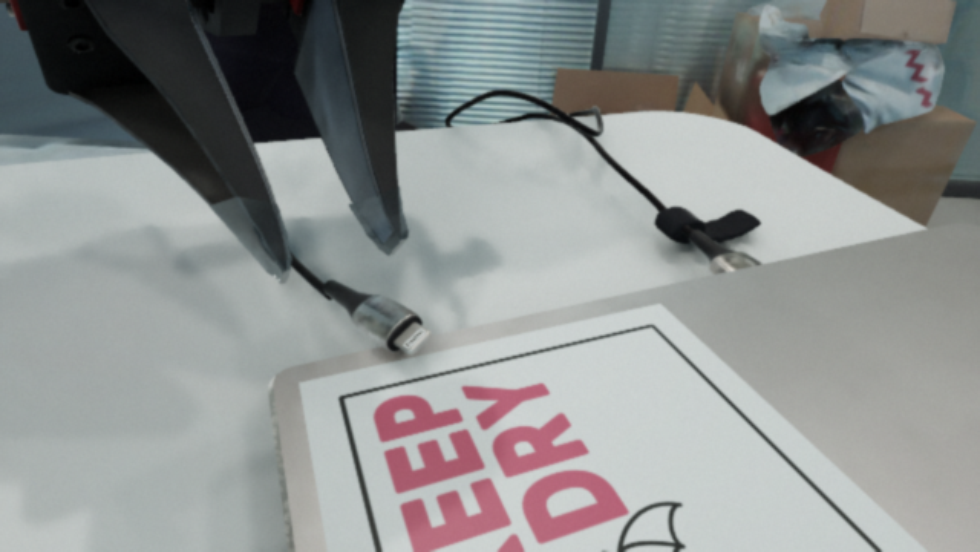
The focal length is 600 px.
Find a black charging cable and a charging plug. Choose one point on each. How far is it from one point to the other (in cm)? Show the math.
Black charging cable: pixel (740, 226), depth ≈ 22.9 cm
Charging plug: pixel (392, 331), depth ≈ 13.1 cm
Gap across the image ≈ 12.1 cm
Depth gap = 22.9 - 13.1 = 9.8 cm
Total distance = √(gap across the image² + depth gap²) = √(12.1² + 9.8²) = 15.6 cm
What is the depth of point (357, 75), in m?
0.151
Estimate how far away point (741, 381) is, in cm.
13.0
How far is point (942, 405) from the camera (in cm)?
12.5
